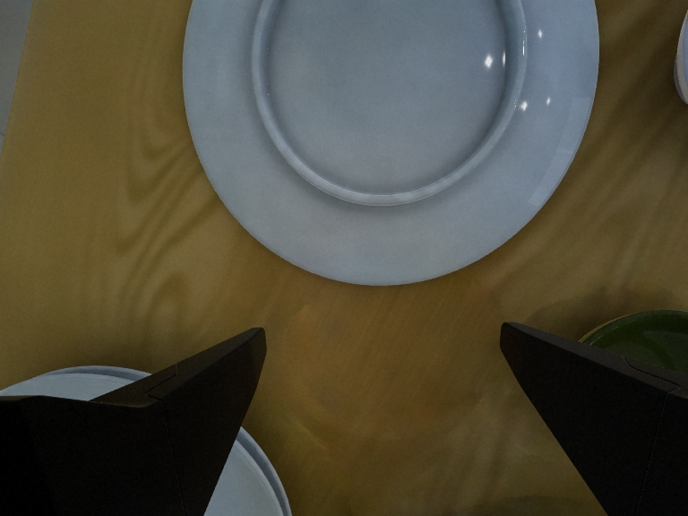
In this camera frame, the fingers aim at the spot at pixel <558, 73> once they move up.
Along its own axes, the gripper should go toward the spot at pixel <274, 62> by 47mm left and 110mm up.
In this image, the spot at pixel <454, 99> sits on the gripper's right.
The forward offset of the spot at pixel <274, 62> from the gripper's fingertips along the gripper's axis is 53mm.
To line the gripper up with the spot at pixel <558, 73>, it needs to move 82mm right.
Measured from the camera, the spot at pixel <454, 99> is 132mm away.
